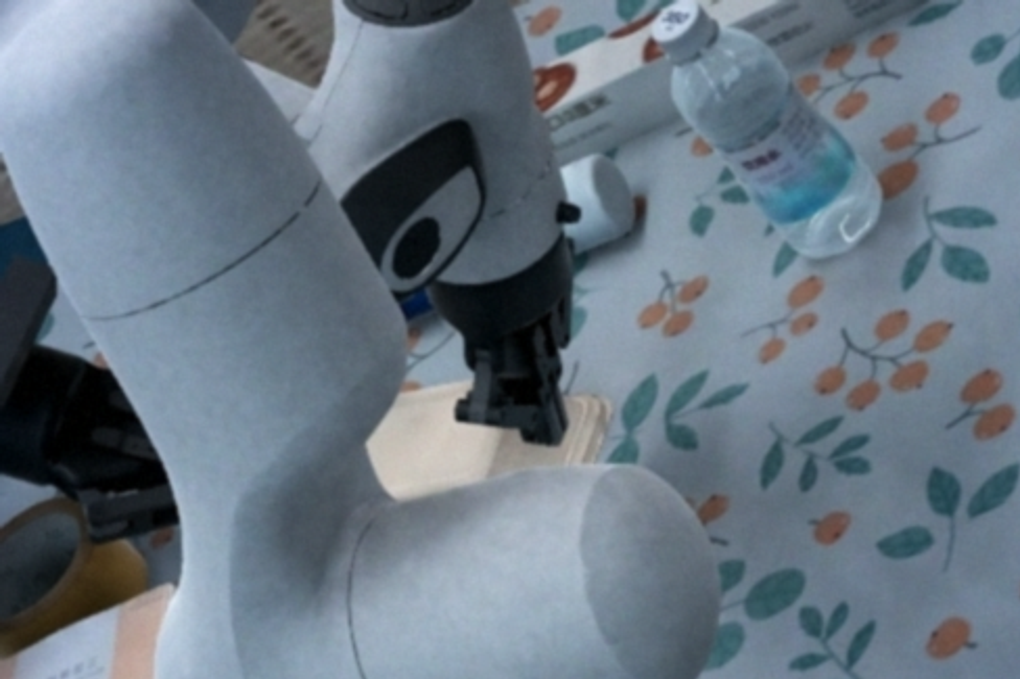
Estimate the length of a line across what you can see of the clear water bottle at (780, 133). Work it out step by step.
True size ≈ 5.5 cm
Edge pixels: (733, 173), (814, 107)
Apparent size = √((814 − 733)² + (173 − 107)²) = 104 px
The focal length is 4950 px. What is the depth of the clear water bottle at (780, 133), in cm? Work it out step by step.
Distance = focal length × true size / apparent size = 4950 × 5.5 / 104 = 261.8 cm
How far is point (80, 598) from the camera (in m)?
2.759
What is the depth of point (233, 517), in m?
1.941
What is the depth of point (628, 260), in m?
2.739
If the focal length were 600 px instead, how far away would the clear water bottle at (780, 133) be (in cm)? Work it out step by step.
Distance = focal length × true size / apparent size = 600 × 5.5 / 104 = 31.7 cm
